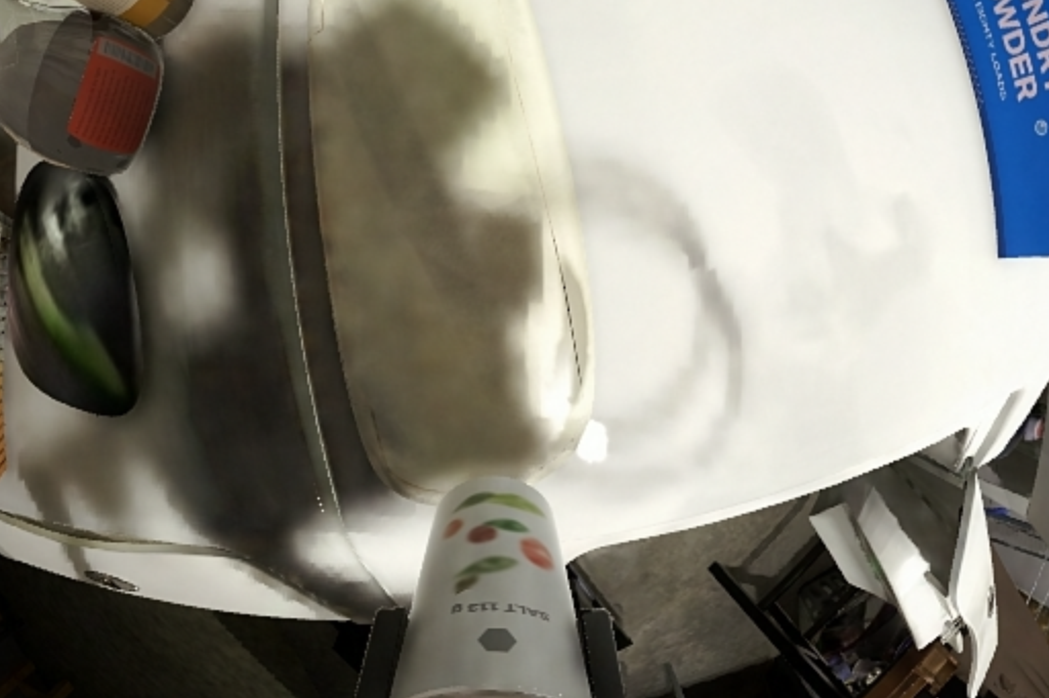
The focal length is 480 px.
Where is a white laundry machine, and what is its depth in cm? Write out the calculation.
Position in the image: (414, 197)
Edges: (321, 232), (575, 193)
Size in pixels = sqrt((575 - 321)^2 + (232 - 193)^2) = 257 px
Physical size: about 12.6 cm
Depth = focal length * physical size / size in pixels = 480 * 12.6 / 257 = 23.5 cm
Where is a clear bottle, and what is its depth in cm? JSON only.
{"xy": [103, 62], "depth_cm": 16.8}
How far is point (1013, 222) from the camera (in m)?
0.20
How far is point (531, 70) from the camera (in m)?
0.22
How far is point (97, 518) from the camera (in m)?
0.25
